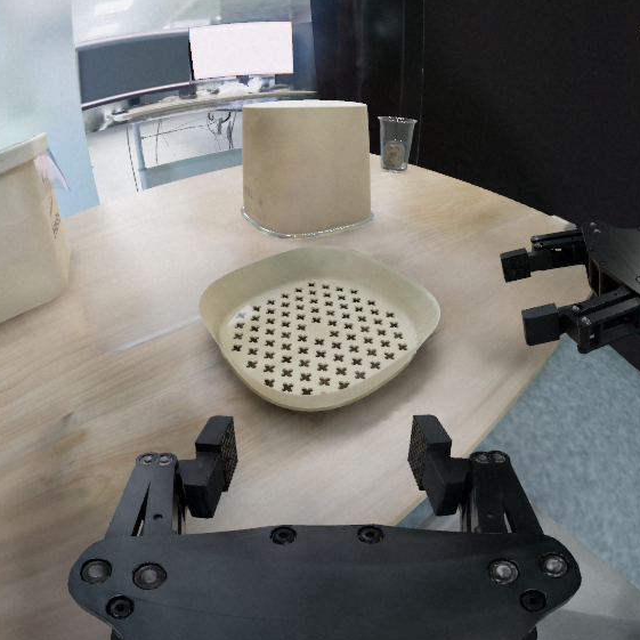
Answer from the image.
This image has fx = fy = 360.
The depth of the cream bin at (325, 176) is 32 centimetres.
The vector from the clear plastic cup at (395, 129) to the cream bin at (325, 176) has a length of 30 centimetres.
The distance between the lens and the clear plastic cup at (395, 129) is 53 centimetres.
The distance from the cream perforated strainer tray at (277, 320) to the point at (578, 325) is 18 centimetres.
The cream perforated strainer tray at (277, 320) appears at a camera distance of 24 centimetres.
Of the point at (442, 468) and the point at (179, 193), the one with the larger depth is the point at (179, 193).
